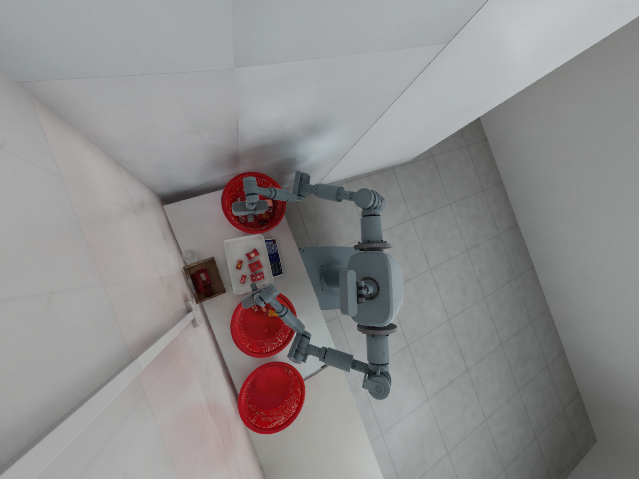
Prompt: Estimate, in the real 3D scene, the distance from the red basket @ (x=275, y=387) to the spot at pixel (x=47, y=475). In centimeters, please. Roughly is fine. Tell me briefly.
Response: About 128 cm apart.

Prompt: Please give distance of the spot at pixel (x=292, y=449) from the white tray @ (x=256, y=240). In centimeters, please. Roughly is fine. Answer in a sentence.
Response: It comes to 120 cm.

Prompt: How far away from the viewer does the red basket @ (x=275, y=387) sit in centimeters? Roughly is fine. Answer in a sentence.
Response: The camera is 144 cm from the red basket @ (x=275, y=387).

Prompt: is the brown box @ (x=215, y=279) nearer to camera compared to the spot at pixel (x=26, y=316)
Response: no

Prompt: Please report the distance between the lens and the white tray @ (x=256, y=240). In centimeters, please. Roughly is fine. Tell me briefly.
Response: Maybe 141 cm.

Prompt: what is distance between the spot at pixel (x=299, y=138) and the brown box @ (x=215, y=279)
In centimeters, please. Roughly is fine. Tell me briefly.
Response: Straight line: 88 cm.

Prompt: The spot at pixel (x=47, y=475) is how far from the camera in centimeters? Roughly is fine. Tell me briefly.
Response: 30 cm or so.

